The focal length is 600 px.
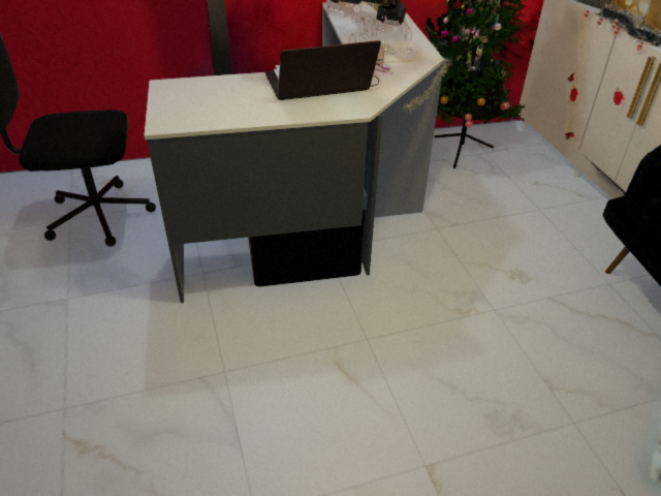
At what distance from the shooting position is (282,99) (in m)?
2.24

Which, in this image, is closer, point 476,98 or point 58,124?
point 58,124

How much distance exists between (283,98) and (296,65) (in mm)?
169

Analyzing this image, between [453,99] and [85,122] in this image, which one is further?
[453,99]

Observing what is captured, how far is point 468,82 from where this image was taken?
3090 mm

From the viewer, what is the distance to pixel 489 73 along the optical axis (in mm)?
3024

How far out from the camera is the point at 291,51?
2.04 meters

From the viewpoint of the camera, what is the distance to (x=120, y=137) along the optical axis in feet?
8.79

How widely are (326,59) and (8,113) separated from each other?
1406mm

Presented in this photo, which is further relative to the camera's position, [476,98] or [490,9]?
[476,98]

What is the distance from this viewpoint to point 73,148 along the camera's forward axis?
2600 millimetres

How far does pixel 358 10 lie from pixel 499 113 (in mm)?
908

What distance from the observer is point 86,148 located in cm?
260.2

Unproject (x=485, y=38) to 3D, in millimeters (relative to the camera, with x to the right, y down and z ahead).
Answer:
(756, -1018, 2939)

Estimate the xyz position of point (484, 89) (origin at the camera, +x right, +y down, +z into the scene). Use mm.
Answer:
(787, -808, 3077)

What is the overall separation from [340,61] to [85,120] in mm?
1336

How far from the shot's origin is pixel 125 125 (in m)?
2.78
